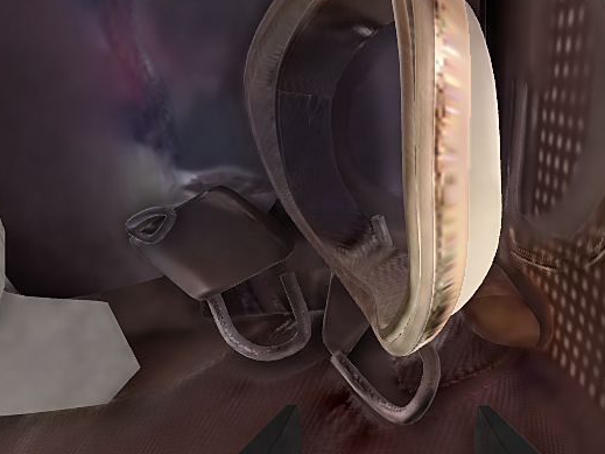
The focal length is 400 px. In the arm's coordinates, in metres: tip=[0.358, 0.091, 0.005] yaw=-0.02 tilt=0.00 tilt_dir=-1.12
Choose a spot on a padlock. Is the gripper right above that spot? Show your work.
Padlock: at (336, 329)
Where the gripper would land: (384, 298)
Offset right in the picture ≈ -0.020 m
Offset up in the picture ≈ -0.007 m
Picture right, in the arm's axes = (cos(yaw), sin(yaw)) = (cos(-0.02), sin(-0.02)) = (1.000, -0.020)
Picture up, in the arm's axes = (-sin(yaw), cos(yaw)) = (0.020, 1.000)
Move = offset right * picture right + offset up * picture up = -0.020 * (1.000, -0.020) + (-0.007) * (0.020, 1.000) = (-0.020, -0.007) m
Target = tip + move = (0.358, 0.091) + (-0.020, -0.007) = (0.338, 0.084) m
Distance to move = sqrt((-0.020)^2 + (-0.007)^2) = 0.021 m
Lined up (within 0.02 m)? 0.021 >= 0.02, so no
